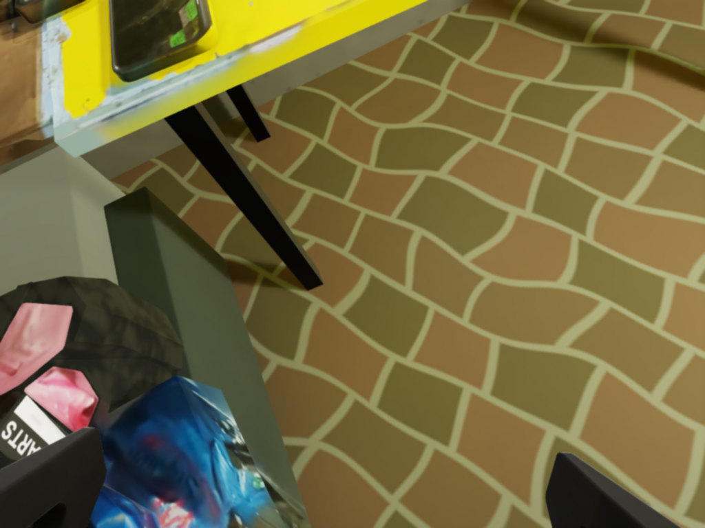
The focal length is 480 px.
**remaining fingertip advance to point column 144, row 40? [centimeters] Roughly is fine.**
34 centimeters

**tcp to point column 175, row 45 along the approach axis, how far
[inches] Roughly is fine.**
13 inches

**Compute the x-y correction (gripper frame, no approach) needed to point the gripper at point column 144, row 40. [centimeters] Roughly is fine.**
16 centimeters left, 10 centimeters up

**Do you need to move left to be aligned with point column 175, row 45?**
Yes

